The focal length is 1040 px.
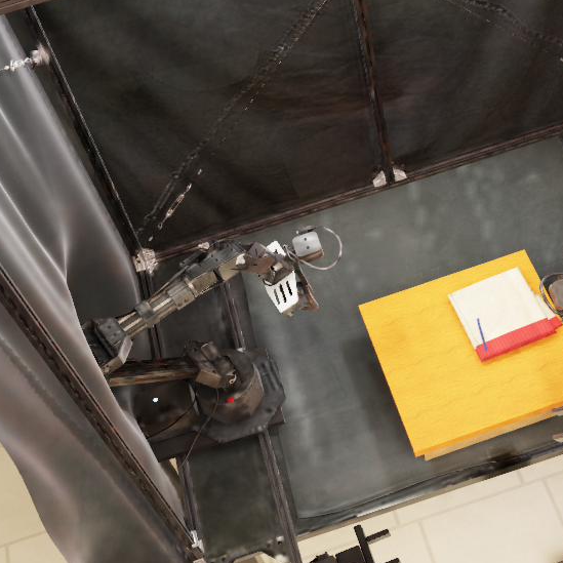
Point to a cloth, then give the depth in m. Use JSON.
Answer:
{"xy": [507, 307], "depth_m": 2.008}

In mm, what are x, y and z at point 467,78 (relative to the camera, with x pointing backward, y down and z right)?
(-2226, -440, 402)

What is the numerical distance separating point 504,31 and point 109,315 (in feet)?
3.27

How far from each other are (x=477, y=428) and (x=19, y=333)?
0.90 metres

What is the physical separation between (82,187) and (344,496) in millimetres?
767

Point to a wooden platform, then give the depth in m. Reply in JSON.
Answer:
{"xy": [426, 346], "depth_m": 2.015}

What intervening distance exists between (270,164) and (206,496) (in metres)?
0.72

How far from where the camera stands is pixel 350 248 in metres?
2.31

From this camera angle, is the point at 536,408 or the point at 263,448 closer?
the point at 536,408

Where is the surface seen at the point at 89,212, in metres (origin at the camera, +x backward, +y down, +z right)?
(-1.980, -0.129, -0.360)

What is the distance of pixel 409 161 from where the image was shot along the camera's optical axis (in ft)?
7.81

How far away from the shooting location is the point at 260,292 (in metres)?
2.28

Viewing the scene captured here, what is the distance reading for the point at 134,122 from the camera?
211.0cm

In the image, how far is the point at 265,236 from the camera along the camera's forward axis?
2374 millimetres

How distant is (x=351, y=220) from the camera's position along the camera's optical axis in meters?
2.35

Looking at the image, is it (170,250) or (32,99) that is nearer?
(32,99)

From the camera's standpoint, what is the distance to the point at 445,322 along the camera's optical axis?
2037 millimetres

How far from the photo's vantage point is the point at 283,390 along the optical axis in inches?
82.28
